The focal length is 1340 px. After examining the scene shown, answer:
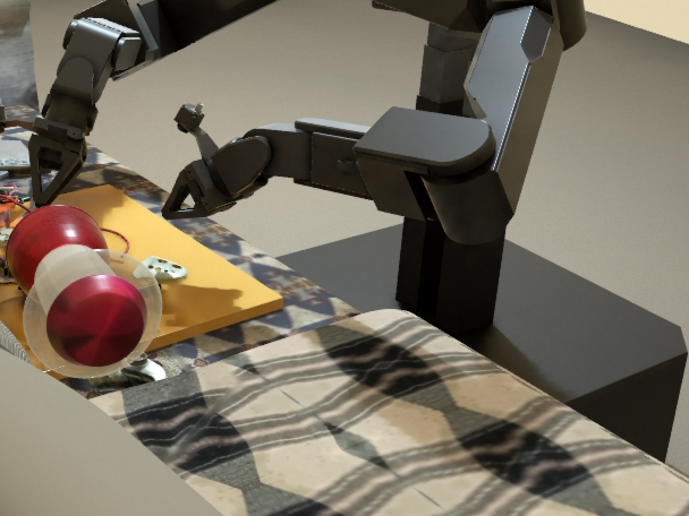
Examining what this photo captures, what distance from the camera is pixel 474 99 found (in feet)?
5.015

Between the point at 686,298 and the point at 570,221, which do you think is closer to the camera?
the point at 686,298

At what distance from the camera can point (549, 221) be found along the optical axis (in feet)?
10.454

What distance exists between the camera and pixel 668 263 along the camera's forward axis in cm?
302.0

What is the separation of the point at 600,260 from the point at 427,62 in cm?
112.7

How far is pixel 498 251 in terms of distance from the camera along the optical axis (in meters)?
2.078

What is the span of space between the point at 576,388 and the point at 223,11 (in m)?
0.764

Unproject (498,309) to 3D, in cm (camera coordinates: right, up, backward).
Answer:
(24.9, -8.4, -218.6)

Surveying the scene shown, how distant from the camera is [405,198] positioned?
1502 millimetres

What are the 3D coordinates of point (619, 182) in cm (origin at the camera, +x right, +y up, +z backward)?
(70.4, 19.3, -345.4)

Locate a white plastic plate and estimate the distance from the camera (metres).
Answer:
(169, 271), 1.770 metres

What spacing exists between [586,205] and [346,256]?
44.93 inches

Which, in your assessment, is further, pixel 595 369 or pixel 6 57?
pixel 6 57

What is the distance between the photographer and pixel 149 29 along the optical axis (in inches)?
79.73

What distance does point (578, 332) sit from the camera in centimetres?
213.6

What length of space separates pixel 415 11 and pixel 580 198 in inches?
62.98

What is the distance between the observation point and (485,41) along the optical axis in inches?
63.48

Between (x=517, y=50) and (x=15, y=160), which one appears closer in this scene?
(x=517, y=50)

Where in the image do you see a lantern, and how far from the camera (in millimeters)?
(88,324), 1479 millimeters
